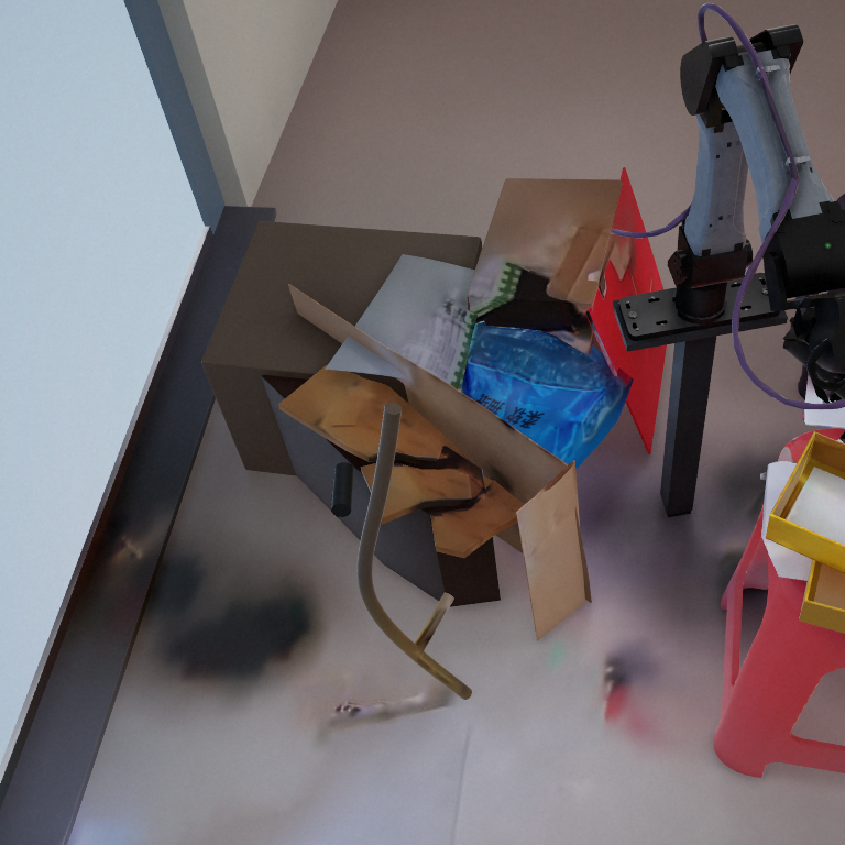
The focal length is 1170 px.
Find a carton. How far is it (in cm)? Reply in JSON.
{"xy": [557, 238], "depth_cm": 181.9}
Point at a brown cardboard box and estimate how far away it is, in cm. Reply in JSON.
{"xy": [546, 567], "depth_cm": 167.1}
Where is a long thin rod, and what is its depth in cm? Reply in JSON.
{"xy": [363, 568], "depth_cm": 150.3}
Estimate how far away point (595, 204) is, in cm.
184.2
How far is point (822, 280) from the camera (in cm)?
107.6
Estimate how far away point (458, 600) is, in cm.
183.7
